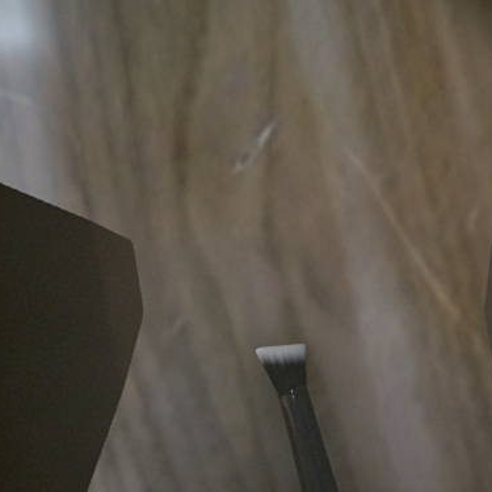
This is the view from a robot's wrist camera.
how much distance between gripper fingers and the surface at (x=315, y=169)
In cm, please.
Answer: 9.8 centimetres
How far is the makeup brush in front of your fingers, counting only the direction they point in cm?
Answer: 5.7 centimetres
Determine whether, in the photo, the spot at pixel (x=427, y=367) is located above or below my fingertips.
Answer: below
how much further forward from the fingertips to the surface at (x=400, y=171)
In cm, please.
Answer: 9.2 centimetres
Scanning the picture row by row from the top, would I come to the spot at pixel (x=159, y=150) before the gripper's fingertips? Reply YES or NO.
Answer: YES
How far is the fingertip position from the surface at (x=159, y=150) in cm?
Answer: 10.0 centimetres
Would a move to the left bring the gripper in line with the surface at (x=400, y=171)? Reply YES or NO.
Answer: NO
